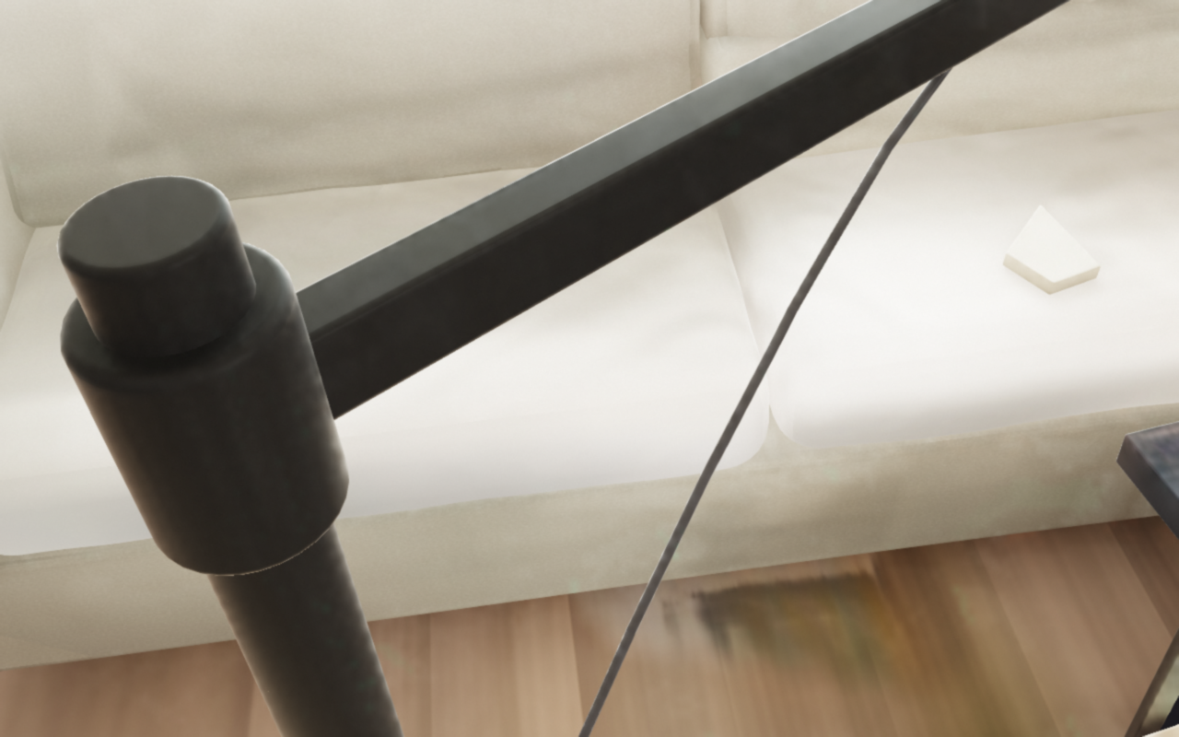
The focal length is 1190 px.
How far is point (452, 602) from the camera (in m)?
1.477
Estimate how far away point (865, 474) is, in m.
1.401
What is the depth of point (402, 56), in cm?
147.7
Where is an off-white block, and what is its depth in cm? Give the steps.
Location: (1039, 256)
Edge pixels: (1019, 233), (1086, 281)
Size in the image = √((1086 − 1019)² + (281 − 233)²) = 82 px
True size ≈ 9.0 cm
Depth = focal length × true size / size in the image = 1190 × 9.0 / 82 = 130.6 cm
